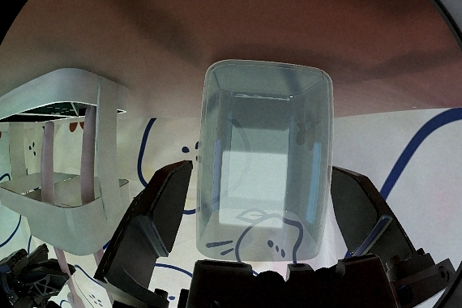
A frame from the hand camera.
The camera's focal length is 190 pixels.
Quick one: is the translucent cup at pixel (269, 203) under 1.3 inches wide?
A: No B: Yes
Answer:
A
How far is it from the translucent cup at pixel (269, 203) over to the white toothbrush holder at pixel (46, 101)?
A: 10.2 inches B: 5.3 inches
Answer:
B
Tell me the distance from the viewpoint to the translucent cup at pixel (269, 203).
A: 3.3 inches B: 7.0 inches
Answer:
A
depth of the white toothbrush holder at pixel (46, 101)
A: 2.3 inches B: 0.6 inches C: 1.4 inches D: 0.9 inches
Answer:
A
